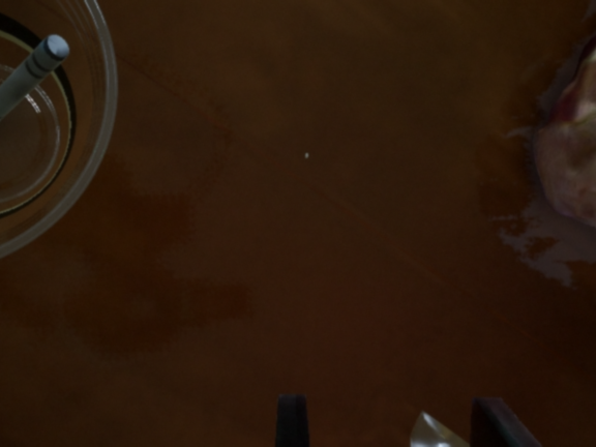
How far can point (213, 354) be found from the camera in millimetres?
283

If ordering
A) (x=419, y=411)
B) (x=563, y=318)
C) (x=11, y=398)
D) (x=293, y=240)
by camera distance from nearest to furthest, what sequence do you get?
(x=11, y=398)
(x=293, y=240)
(x=419, y=411)
(x=563, y=318)

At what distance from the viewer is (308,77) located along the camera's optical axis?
0.295m

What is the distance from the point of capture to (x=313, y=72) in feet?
0.970

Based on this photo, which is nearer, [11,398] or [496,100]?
[11,398]

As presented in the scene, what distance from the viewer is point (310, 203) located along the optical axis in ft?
0.971

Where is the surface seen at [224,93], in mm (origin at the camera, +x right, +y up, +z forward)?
(-33, 58, 283)

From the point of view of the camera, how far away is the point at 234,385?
0.286 m

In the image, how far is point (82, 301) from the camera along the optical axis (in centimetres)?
26.6

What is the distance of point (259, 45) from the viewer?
28.8 cm

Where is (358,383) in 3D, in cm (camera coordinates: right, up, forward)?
(2.9, -7.7, 30.4)

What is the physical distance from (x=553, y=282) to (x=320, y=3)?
190 millimetres

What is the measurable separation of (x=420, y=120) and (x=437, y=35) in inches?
1.73

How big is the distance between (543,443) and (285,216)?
188mm

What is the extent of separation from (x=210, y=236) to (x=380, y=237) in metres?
0.083

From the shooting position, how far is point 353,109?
302mm

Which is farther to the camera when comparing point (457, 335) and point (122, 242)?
point (457, 335)

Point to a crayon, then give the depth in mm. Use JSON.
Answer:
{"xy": [11, 89], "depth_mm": 212}
